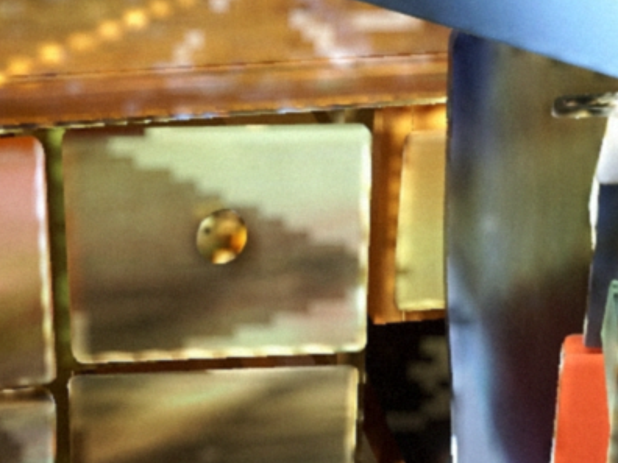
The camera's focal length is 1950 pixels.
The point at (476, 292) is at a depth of 42.8 in.
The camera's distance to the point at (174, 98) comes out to 40.1 in.
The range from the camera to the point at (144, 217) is 42.1 in.
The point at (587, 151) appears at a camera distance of 40.0 in.
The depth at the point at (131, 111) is 40.0 in.
